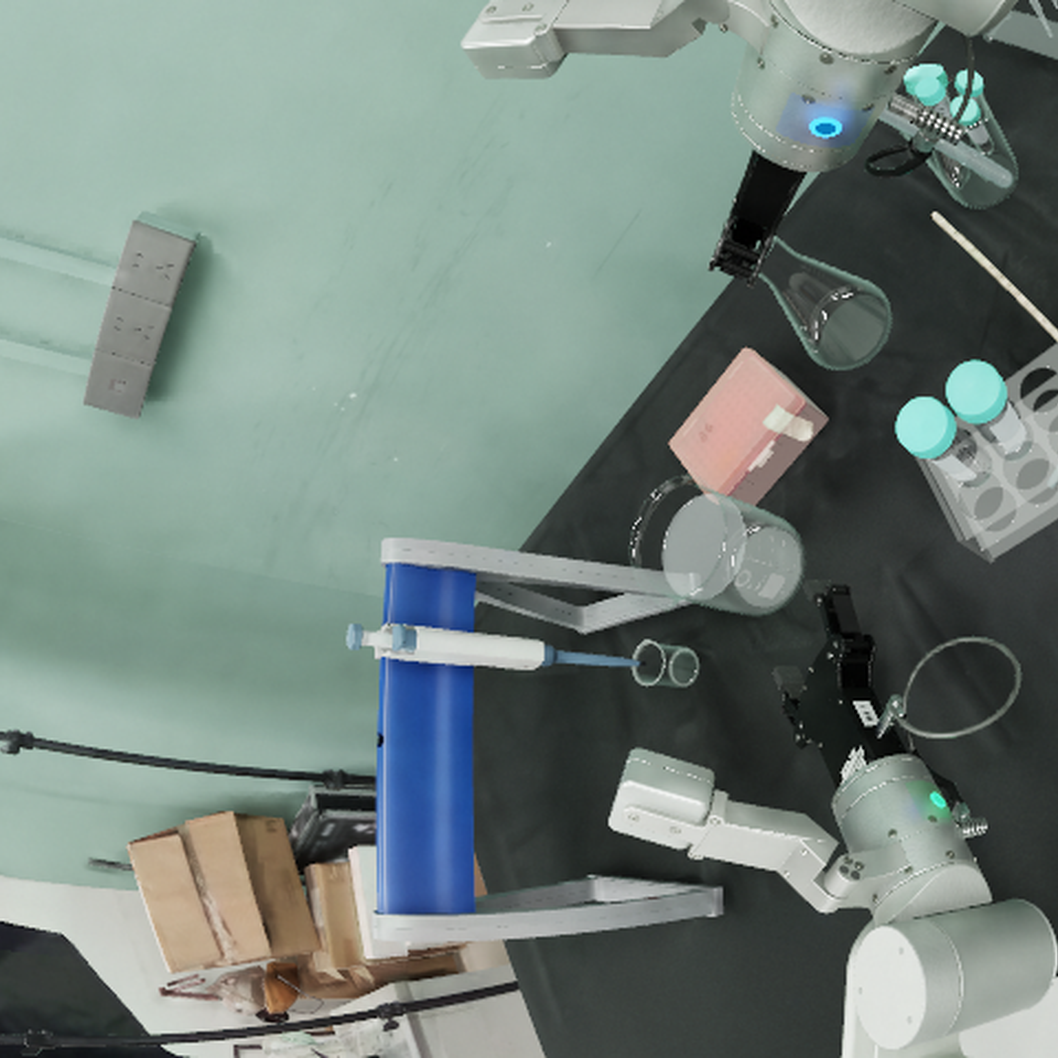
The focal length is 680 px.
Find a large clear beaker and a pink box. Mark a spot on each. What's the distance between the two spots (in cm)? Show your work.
Large clear beaker: pixel (752, 567), depth ≈ 47.6 cm
Pink box: pixel (761, 408), depth ≈ 52.8 cm
Difference across the image ≈ 12.5 cm
Depth difference = 52.8 - 47.6 = 5.2 cm
Total distance = √(difference across the image² + depth difference²) = √(12.5² + 5.2²) = 13.5 cm
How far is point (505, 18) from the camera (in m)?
0.223
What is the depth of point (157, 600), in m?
0.983
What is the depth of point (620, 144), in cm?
77.5
